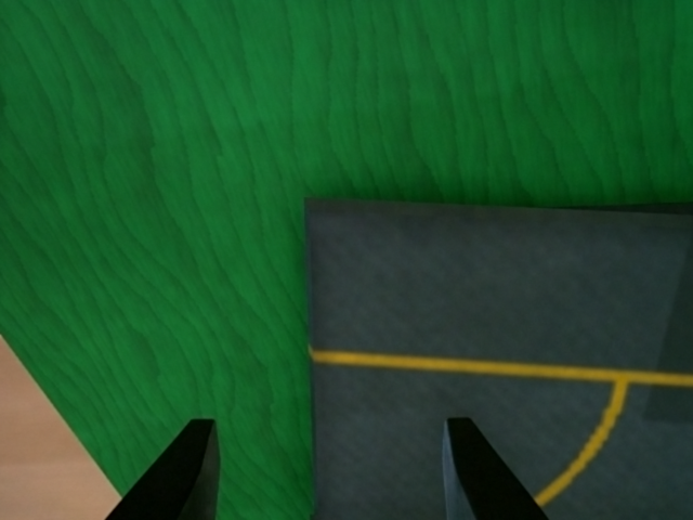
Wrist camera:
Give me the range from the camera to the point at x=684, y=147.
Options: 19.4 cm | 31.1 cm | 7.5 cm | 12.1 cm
12.1 cm
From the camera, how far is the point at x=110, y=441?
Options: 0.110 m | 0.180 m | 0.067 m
0.180 m
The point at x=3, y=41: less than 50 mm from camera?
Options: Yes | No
No
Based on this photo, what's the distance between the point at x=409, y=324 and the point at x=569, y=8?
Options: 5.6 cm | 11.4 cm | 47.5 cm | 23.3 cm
5.6 cm
